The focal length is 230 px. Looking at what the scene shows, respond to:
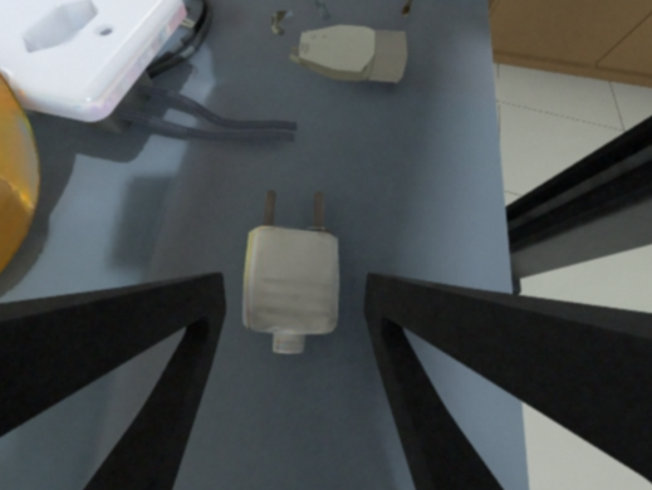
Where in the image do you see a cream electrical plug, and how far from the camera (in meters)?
(348, 54), 0.123 meters

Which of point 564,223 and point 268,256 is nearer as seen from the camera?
point 268,256

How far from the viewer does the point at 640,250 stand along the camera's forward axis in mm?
1051

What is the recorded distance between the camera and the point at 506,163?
1.135 metres

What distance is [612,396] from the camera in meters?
0.022

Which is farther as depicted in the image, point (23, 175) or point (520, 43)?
point (520, 43)

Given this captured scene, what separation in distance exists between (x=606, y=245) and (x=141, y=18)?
0.593 meters

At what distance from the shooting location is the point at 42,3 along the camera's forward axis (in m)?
0.077

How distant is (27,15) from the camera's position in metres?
0.073

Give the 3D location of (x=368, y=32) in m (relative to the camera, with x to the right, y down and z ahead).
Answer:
(0.019, -0.117, 0.130)

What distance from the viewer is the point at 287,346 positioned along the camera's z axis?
7.2 centimetres

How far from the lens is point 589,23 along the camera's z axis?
1220 millimetres

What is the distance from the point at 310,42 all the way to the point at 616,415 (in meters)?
0.163

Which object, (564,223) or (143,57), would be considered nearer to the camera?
(143,57)

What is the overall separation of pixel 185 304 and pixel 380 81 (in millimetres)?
153

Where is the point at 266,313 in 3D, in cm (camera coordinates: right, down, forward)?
(-2.1, 2.1, 7.2)

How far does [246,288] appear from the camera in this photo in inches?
3.03

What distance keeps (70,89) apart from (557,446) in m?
1.143
